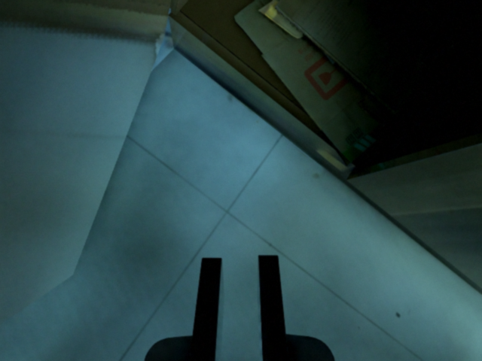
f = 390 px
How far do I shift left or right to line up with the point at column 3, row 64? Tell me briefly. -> Probably 8 cm to the left.
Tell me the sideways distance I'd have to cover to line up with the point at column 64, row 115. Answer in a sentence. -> I'd say 10 cm to the left.
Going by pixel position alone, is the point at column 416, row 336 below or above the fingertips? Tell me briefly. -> The point at column 416, row 336 appears below the fingertips in the shot.
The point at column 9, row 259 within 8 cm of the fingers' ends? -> no
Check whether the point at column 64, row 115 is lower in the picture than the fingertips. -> No.
